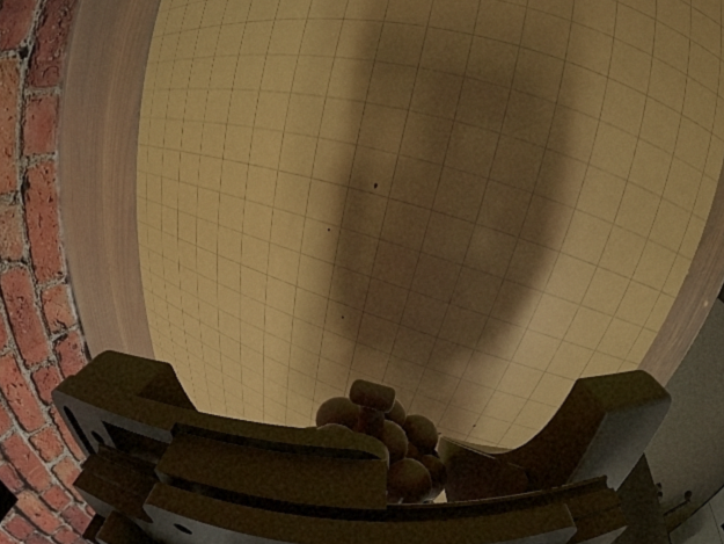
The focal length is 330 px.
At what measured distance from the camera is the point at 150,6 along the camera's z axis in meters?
0.196

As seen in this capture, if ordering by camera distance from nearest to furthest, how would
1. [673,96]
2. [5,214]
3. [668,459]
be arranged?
[673,96] → [5,214] → [668,459]

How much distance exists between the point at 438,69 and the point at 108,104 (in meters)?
0.341

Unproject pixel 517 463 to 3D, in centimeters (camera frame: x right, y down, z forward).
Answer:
(3.8, 4.8, 6.6)

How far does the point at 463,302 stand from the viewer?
0.619ft

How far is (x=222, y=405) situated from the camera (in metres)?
0.323

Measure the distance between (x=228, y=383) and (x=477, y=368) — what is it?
0.238m

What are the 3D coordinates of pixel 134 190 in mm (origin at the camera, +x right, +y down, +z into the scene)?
(-227, -79, 269)

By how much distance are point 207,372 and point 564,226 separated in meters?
0.339

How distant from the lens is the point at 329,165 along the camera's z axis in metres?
0.190

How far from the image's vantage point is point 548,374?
0.183m

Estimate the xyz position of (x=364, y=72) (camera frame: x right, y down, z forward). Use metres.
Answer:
(0.000, -0.112, 0.163)

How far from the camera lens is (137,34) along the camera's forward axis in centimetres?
21.1

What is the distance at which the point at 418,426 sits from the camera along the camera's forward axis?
12.3cm

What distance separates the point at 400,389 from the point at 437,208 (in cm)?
13.1

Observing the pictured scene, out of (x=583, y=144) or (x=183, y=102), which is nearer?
(x=583, y=144)

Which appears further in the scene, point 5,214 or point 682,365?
point 682,365

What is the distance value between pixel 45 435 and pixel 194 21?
738 millimetres

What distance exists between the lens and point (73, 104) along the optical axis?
28.1 centimetres

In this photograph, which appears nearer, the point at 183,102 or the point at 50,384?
the point at 183,102

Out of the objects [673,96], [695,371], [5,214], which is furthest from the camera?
[695,371]

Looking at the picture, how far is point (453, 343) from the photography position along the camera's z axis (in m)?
0.200

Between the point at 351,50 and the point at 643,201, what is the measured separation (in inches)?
7.31
